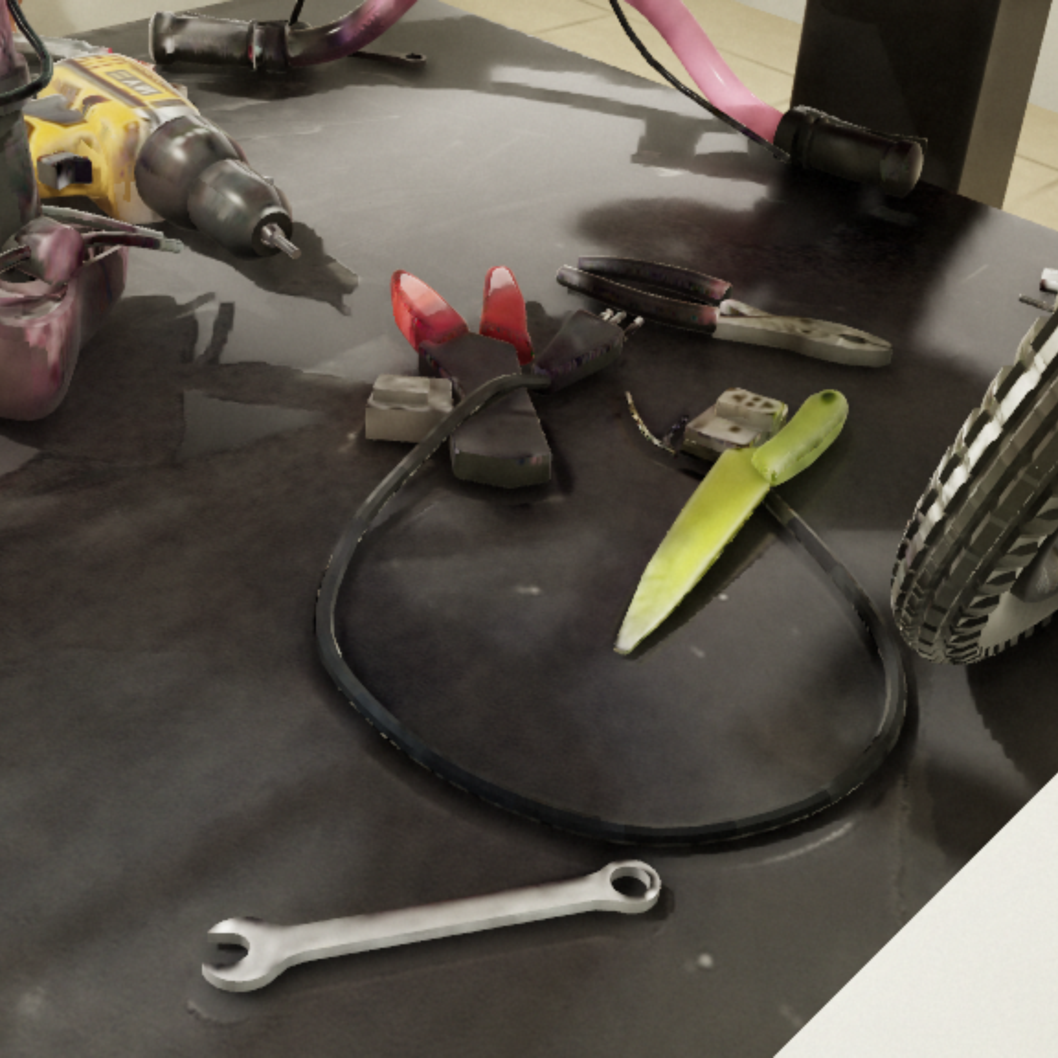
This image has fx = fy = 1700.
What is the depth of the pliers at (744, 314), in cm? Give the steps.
Physical span ≈ 17.4 cm
Opposite edges: (560, 267), (892, 352)
Span in the image = sqrt((892 - 560)^2 + (352 - 267)^2) = 343 px
Depth = focal length * physical span / span in the image = 1700 * 17.4 / 343 = 86.2 cm
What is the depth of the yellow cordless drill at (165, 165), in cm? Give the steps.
Physical span ≈ 6.8 cm
Opposite edges: (148, 223), (186, 99)
Span in the image = sqrt((186 - 148)^2 + (223 - 99)^2) = 130 px
Depth = focal length * physical span / span in the image = 1700 * 6.8 / 130 = 88.9 cm
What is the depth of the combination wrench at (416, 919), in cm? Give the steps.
Physical span ≈ 12.6 cm
Opposite edges: (248, 953), (655, 871)
Span in the image = sqrt((655 - 248)^2 + (953 - 871)^2) = 415 px
Depth = focal length * physical span / span in the image = 1700 * 12.6 / 415 = 51.6 cm
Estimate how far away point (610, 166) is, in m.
1.02
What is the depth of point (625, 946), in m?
0.51
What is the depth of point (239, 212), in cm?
82.1
